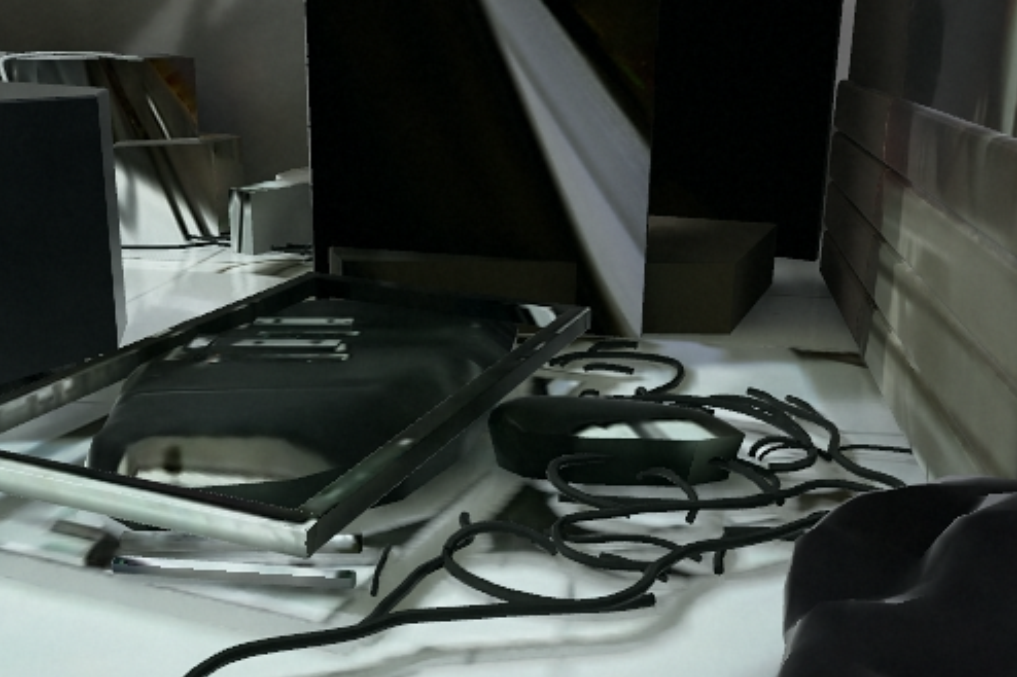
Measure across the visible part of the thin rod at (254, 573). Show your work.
Physical span: about 13.8 cm
Endpoints: (111, 564), (356, 580)
Apparent span = sqrt((356 - 111)^2 + (580 - 564)^2) = 246 px
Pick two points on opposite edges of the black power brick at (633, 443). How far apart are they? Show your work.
Physical span: about 16.9 cm
Endpoints: (490, 433), (738, 451)
Apparent span = sqrt((738 - 490)^2 + (451 - 433)^2) = 249 px
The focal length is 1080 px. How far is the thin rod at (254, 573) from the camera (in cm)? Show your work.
Distance from the camera = focal length * physical span / apparent span = 1080 * 13.8 / 246 = 60.6 cm
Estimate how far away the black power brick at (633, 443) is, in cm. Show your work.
Distance from the camera = focal length * physical span / apparent span = 1080 * 16.9 / 249 = 73.3 cm
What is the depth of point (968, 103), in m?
0.723
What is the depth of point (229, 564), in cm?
59.6
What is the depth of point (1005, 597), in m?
0.409
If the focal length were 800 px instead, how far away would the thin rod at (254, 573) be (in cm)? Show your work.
Distance from the camera = focal length * physical span / apparent span = 800 * 13.8 / 246 = 44.9 cm
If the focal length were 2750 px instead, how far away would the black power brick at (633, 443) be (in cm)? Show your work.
Distance from the camera = focal length * physical span / apparent span = 2750 * 16.9 / 249 = 186.6 cm
